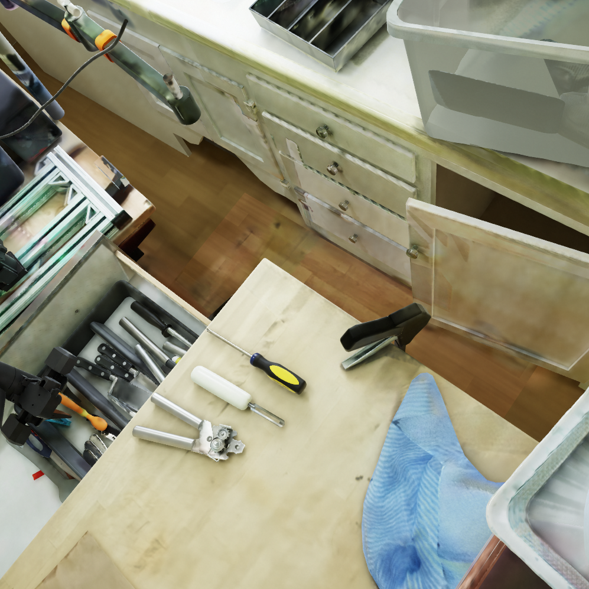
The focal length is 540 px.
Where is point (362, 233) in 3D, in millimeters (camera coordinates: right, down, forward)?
(204, -182, 1630)

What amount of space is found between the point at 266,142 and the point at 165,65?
350mm

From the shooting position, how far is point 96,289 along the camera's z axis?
1.15 m

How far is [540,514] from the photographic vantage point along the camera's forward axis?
56.5cm

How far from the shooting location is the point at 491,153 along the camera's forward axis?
91.0 cm

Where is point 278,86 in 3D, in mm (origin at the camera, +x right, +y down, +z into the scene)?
(-35, -463, 1217)

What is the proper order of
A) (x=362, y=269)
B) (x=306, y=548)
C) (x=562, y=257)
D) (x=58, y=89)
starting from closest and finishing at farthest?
(x=306, y=548), (x=562, y=257), (x=362, y=269), (x=58, y=89)

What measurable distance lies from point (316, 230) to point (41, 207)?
37.72 inches

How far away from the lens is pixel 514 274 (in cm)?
111.4

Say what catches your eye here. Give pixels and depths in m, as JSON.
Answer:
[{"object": "open door", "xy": [523, 294], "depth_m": 1.179}, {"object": "utensils", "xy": [137, 395], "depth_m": 1.078}]

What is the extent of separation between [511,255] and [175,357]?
2.269ft

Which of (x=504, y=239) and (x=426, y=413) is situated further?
(x=504, y=239)

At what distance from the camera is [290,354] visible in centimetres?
86.5

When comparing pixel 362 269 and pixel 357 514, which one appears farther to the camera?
pixel 362 269

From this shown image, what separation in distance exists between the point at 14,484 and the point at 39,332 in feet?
1.03

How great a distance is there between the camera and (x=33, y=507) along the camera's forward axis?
3.510 ft

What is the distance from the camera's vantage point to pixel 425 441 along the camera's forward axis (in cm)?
76.7

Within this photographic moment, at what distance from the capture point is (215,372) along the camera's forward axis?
88.1cm
